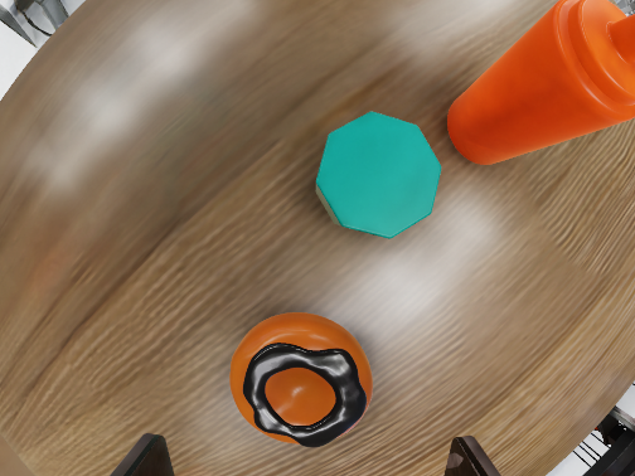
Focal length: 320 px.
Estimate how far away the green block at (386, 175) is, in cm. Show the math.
Actual size ≈ 3.7 cm
Edge pixels: (321, 159), (437, 189)
Apparent size = sqrt((437 - 321)^2 + (189 - 159)^2) = 120 px
Distance from the camera = focal length * actual size / apparent size = 320 * 3.7 / 120 = 9.9 cm
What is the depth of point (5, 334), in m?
0.138
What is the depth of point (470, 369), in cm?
14.1
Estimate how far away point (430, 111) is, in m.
0.136
